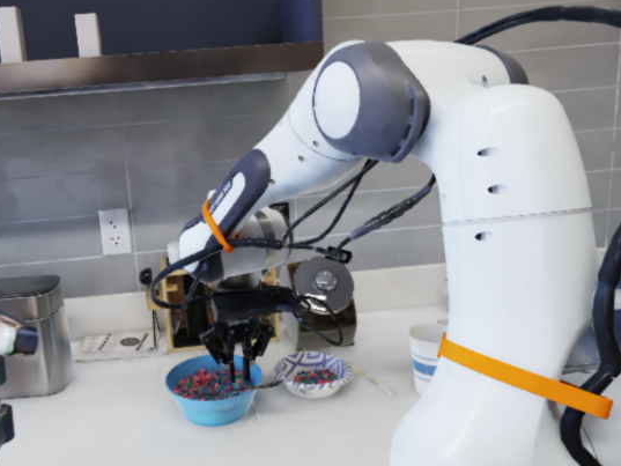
- greater camera distance (point (562, 36), the blue bowl located at (217, 418)): point (562, 36)
- camera-to-point (254, 339) distance (meters): 1.3
- depth to the purple patterned paper bowl located at (298, 361) (meters): 1.2
- depth diff point (272, 455) - point (470, 308) (meters): 0.4
- point (404, 190) distance from viewpoint (meters): 1.4
- point (110, 241) z distance from camera (meters): 1.3
- viewer distance to point (125, 199) (meters): 1.3
